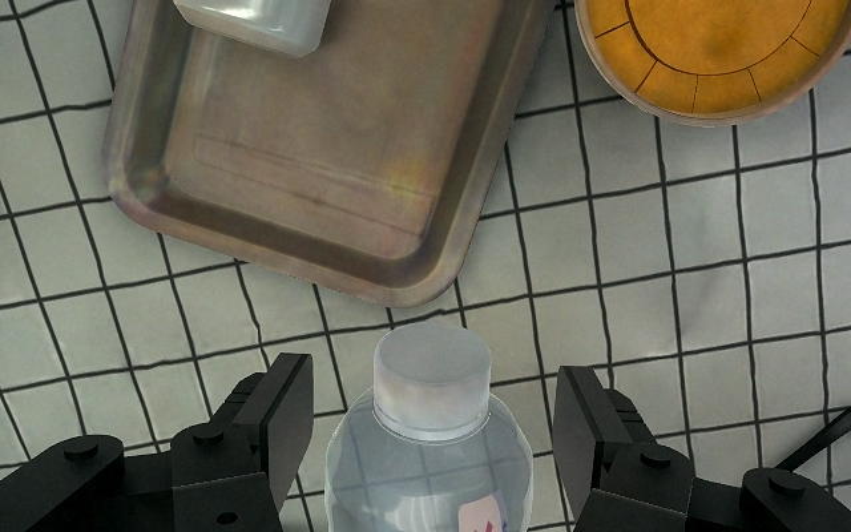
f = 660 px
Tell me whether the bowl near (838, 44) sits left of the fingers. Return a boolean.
false
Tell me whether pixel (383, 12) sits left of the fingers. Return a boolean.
true
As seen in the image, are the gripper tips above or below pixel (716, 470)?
above
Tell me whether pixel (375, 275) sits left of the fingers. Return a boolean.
true
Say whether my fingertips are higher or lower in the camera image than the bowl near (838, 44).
lower
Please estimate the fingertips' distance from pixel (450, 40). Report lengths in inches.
8.6 inches
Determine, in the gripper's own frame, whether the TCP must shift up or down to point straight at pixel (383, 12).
up
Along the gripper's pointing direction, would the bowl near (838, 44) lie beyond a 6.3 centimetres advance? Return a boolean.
true
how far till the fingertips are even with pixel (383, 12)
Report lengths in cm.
19.6 centimetres
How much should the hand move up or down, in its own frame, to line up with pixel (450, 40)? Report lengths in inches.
up: 3.7 inches
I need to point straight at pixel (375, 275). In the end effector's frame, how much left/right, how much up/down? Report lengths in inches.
left: 1.3 inches, then down: 0.8 inches
